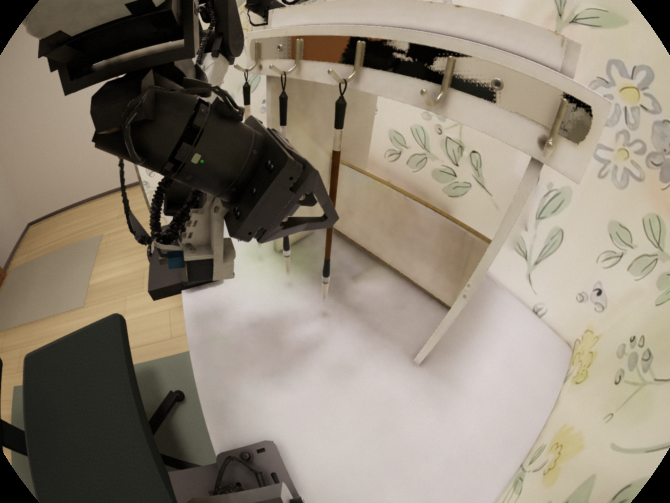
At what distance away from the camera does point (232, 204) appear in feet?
0.576

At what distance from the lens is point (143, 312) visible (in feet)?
3.699

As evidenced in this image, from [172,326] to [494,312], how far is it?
1.303 m

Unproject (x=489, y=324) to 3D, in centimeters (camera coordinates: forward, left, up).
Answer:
(39.1, -26.2, -12.4)

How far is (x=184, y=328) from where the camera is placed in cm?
110.4

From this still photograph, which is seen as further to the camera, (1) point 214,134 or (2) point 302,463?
(2) point 302,463

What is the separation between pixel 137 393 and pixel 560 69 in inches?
34.48

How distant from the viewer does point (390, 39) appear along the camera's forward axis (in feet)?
0.506

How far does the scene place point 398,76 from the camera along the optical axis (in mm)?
168

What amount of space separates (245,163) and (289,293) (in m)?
0.285

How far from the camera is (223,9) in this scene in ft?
0.893

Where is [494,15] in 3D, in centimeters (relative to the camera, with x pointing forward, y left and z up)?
(10.3, -10.4, 15.3)

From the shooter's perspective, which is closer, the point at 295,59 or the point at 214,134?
the point at 214,134

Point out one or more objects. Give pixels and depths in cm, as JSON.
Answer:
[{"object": "brown calligraphy brush", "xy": [335, 164], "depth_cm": 23.2}]

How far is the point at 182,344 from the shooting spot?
104.2 centimetres

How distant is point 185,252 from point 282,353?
203 millimetres

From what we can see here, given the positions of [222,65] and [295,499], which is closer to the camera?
[295,499]

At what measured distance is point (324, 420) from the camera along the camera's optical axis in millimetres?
276
